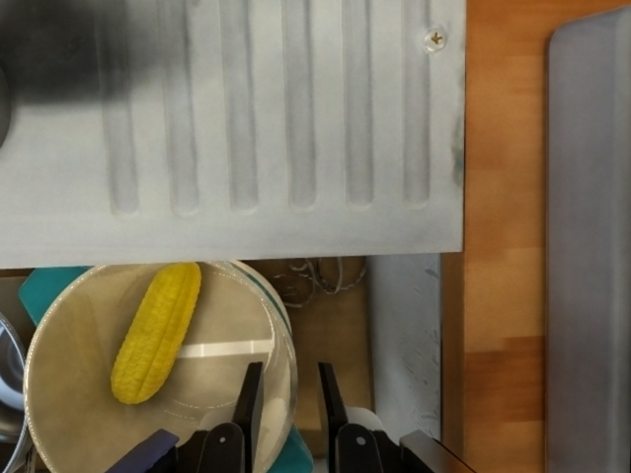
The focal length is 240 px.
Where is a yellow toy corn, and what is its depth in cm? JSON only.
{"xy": [147, 331], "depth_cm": 13.6}
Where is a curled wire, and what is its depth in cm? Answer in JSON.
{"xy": [340, 266], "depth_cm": 16.3}
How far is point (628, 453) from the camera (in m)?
0.07
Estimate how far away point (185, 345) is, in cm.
16.4
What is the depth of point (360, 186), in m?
0.08
